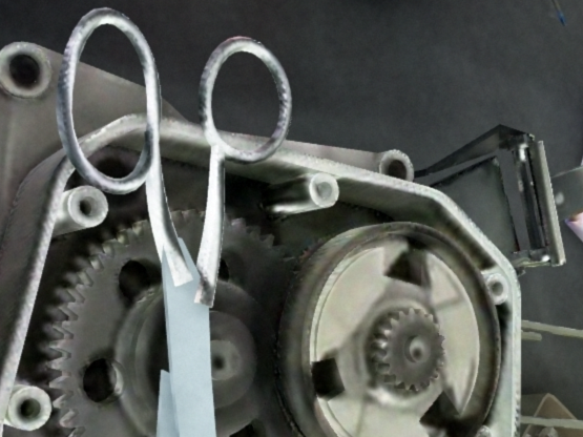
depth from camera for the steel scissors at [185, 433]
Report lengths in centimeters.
25.6
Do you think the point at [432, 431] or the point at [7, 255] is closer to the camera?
point at [7, 255]
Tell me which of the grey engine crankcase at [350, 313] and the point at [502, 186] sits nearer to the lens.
grey engine crankcase at [350, 313]
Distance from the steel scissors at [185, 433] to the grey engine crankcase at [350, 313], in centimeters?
7.1
